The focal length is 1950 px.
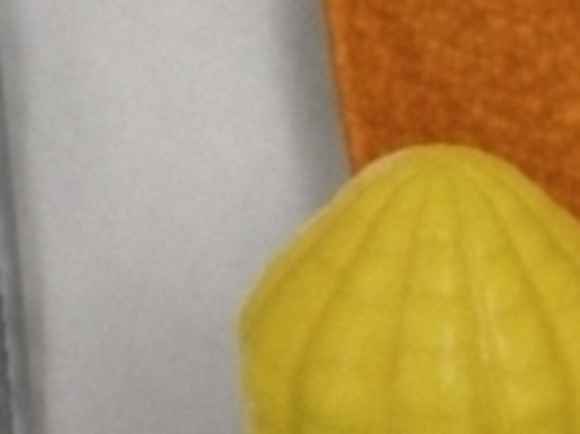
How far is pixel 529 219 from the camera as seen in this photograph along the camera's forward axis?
15.1 cm

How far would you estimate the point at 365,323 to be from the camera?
0.15m

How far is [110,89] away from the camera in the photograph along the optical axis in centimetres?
21.3

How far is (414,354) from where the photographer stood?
146mm

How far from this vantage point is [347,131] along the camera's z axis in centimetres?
19.8

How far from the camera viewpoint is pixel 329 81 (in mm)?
211

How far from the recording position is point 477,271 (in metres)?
0.15

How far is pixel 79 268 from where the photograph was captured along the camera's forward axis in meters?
0.22

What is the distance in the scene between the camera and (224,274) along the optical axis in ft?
0.71
